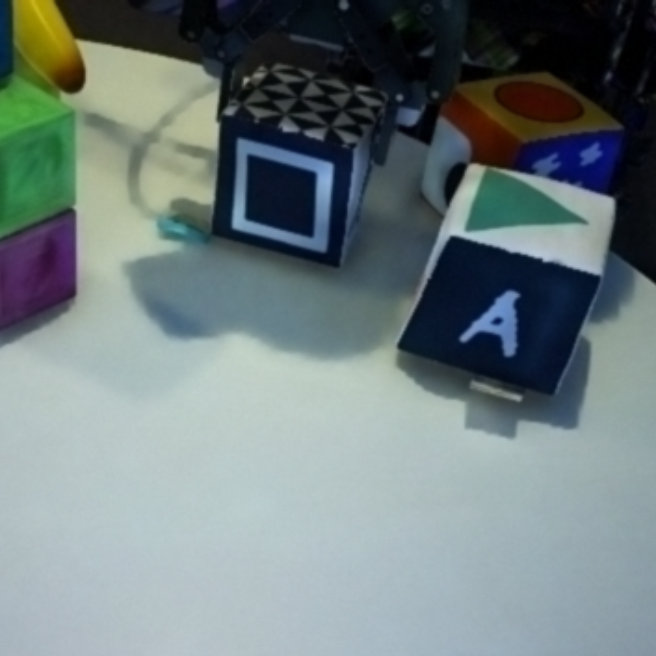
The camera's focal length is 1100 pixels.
1. If you measured the patterned toy cube at (502, 318) with a tape, what would you get along its longest side?
112 mm
2. I'm about to grab the patterned toy cube at (502, 318). How wide is it?
79 mm
3. The green cube at (21, 181) from the patterned toy cube at (502, 318), distance?
240 mm
4. Please report the distance between the lens and the patterned toy cube at (502, 318).
530 mm
5. If I'm looking through this camera, how far away is the green cube at (21, 181)?
518 mm
